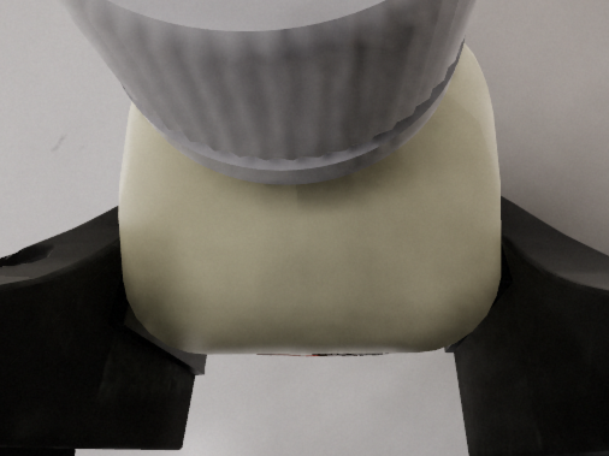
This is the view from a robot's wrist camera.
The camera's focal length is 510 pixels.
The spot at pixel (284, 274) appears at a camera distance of 0.060 metres.
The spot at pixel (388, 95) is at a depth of 0.034 metres.
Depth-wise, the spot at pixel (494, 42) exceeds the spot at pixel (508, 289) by 0.154 metres.
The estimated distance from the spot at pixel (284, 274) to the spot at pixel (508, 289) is 0.044 metres.
